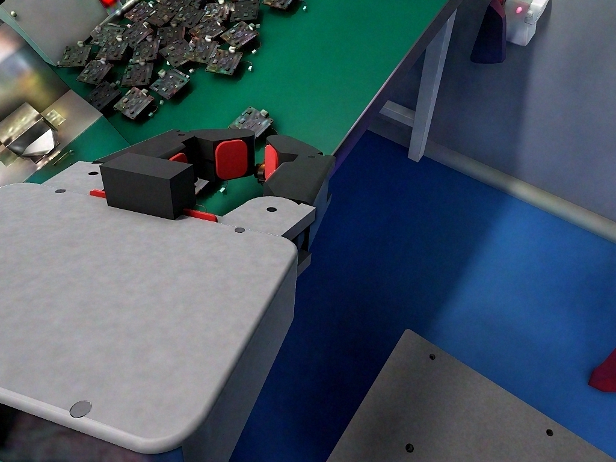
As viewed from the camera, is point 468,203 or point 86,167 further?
point 468,203

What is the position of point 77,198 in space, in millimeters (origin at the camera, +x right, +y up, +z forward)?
(-126, 18, 211)

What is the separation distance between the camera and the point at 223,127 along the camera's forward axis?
0.458 metres

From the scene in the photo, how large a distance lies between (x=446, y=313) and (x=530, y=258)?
0.297m

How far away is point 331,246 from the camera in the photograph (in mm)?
1210

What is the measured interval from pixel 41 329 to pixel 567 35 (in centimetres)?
98.9

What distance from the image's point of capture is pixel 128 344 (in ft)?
0.419

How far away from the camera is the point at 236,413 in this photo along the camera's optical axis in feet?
0.447

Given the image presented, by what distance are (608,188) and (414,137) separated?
527mm

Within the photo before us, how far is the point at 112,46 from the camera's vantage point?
1.721ft

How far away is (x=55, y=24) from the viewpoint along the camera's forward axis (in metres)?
0.513

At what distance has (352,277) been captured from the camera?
115.8 centimetres

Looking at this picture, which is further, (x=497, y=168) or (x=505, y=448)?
(x=497, y=168)

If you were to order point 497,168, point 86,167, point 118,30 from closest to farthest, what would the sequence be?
point 86,167 < point 118,30 < point 497,168

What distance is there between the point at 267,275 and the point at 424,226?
1099mm

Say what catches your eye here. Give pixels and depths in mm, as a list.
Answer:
- circuit board module (242, 33): 499 mm

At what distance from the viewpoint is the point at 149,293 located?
15.0cm

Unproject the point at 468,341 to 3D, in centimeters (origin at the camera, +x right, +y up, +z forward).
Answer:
(43.3, -29.8, 104.0)
